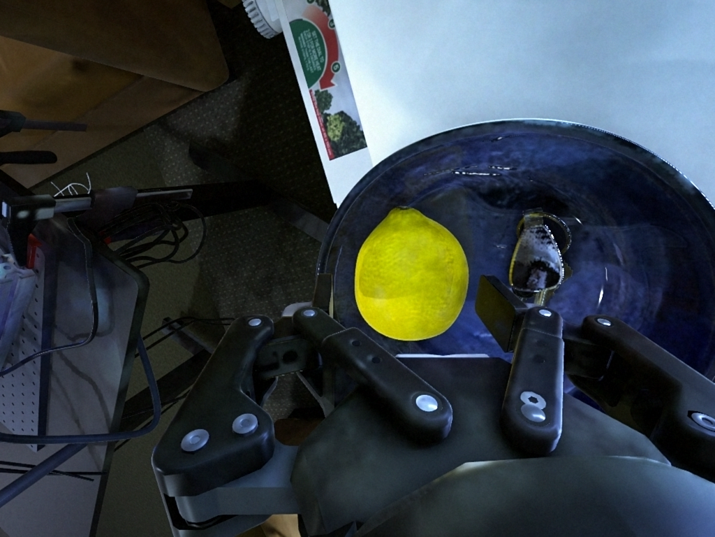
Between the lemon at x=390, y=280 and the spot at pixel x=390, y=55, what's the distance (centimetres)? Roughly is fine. 14 cm
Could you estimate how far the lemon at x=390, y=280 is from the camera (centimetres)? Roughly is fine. 16 cm
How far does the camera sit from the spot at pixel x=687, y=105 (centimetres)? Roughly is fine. 16 cm
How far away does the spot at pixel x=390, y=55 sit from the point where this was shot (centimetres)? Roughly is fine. 20 cm
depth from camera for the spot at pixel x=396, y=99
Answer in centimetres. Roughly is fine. 21 cm
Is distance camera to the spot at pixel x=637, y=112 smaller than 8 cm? Nope
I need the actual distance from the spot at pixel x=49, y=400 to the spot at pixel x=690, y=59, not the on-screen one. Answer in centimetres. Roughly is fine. 86 cm
